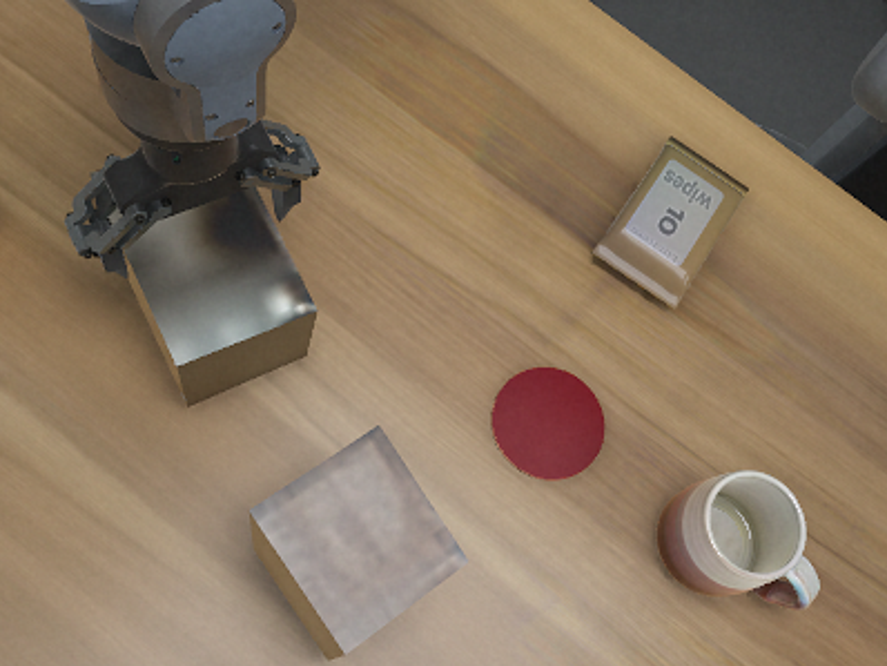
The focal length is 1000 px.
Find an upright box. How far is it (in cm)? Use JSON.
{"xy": [339, 520], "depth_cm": 56.0}
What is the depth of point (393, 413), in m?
0.734
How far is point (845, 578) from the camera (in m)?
0.755
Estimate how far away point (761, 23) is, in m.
1.864
